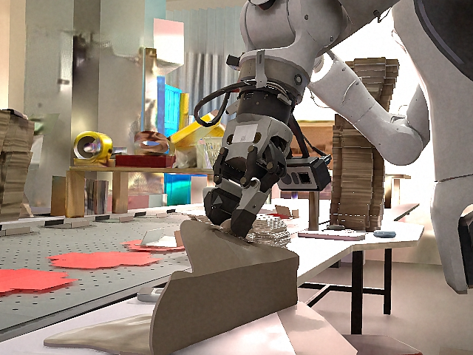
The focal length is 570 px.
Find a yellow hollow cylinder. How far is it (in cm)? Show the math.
Pixel: (81, 148)
Edges: (73, 149), (113, 149)
Size in the image = 113 - 73 = 40 px
True size ≈ 13.9 cm
Depth = focal length · true size / size in the image = 570 · 13.9 / 40 = 198.1 cm
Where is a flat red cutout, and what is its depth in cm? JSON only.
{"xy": [49, 277], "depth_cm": 81.2}
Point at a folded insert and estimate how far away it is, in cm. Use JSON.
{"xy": [177, 242], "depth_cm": 119.0}
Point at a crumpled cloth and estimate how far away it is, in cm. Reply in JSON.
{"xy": [217, 302], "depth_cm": 53.1}
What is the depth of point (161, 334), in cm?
46.7
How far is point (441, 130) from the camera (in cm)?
99.8
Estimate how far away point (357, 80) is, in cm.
139.9
